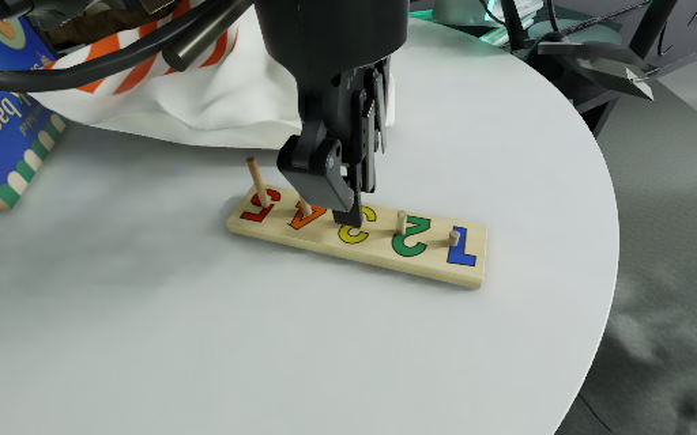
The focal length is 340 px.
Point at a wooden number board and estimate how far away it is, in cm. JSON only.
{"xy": [451, 239], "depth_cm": 25.8}
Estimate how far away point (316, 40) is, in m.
0.15
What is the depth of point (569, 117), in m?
0.39
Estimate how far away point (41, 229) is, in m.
0.33
